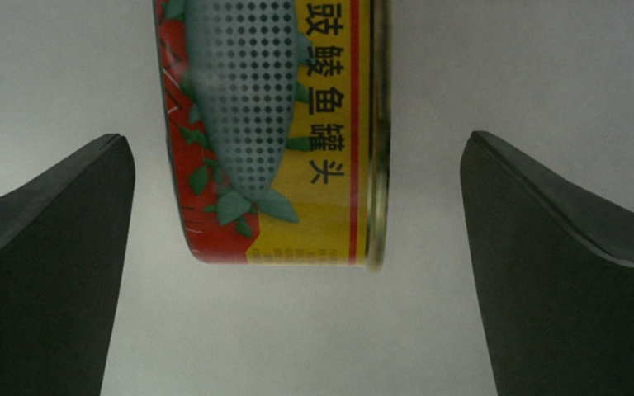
- Tell me the distance between the camera and the spot at (522, 393).
- 4.6 inches
- Tell me the distance between the camera and the spot at (142, 343).
- 8.8 inches
- Tell me the distance between the camera and the spot at (285, 244).
- 5.9 inches
- Tell me the distance between the camera and the spot at (633, 352).
- 3.0 inches
